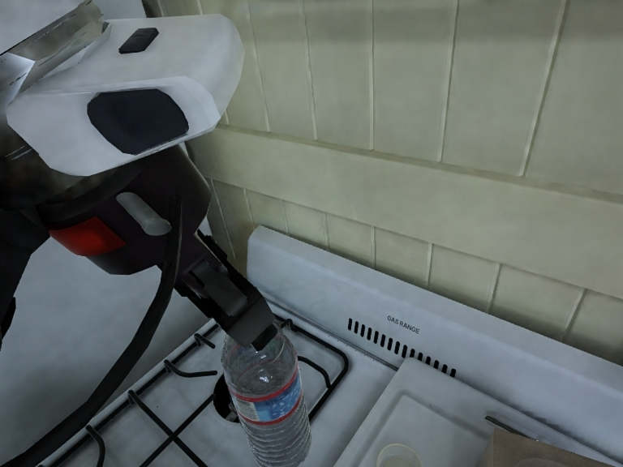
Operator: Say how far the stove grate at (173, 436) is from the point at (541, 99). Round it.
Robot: 0.53 m
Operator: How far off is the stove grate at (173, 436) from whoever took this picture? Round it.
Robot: 0.45 m
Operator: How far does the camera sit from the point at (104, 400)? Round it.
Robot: 0.10 m
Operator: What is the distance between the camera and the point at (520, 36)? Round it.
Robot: 0.31 m
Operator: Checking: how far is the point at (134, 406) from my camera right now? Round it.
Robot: 0.53 m
